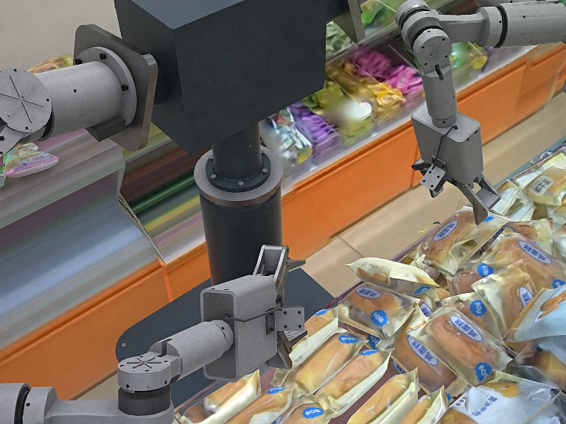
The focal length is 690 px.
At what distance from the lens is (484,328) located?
3.420 feet

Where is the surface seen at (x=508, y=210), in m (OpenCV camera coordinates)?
(0.423, -0.003, 1.302)

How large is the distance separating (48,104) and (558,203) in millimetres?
901

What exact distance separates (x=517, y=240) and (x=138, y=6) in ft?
2.24

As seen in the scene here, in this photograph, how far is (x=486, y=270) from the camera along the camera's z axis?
110.1 centimetres

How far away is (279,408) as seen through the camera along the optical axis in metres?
1.01

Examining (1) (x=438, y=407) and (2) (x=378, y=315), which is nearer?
(1) (x=438, y=407)

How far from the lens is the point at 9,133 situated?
0.74 m

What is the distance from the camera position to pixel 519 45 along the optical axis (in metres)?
0.92

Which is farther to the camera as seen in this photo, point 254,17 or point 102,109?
point 254,17

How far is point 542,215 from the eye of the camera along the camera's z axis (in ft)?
4.19

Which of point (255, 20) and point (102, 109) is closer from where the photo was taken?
point (102, 109)

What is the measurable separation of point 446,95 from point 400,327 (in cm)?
37.2

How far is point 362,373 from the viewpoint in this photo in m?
1.03

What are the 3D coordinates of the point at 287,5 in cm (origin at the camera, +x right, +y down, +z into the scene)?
(0.6, -30.0, 100.6)

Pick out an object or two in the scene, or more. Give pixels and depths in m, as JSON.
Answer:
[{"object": "cake packet", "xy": [462, 244], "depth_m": 1.128}, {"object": "light blue snack bag", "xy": [536, 323], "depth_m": 0.881}, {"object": "wrapped cake", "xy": [332, 347], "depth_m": 1.069}]

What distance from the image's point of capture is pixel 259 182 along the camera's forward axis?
1226 mm

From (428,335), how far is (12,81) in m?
0.66
